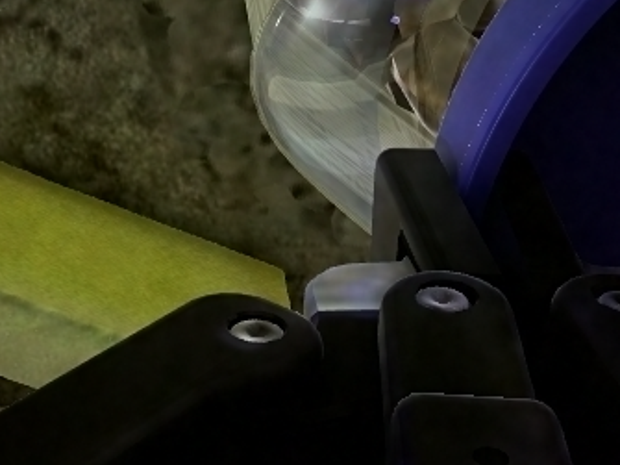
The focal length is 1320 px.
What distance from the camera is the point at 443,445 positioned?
0.10 m

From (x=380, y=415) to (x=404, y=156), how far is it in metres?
0.05

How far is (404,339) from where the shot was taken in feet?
0.38

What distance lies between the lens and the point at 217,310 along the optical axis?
11.9cm

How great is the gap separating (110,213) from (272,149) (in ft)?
0.16

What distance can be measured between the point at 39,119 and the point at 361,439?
0.833ft

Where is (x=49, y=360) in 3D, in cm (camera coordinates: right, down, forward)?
(-6.2, 3.0, 31.1)

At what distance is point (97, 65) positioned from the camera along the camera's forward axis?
0.35m

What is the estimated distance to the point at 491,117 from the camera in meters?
0.15

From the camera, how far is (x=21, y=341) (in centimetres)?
30.9

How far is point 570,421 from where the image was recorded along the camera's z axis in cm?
12.7

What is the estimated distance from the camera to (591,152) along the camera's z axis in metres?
0.17

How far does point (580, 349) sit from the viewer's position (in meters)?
0.12

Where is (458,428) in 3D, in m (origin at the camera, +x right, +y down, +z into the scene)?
(0.010, 0.014, 0.097)

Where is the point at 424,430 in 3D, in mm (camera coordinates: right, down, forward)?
(8, 14, 96)
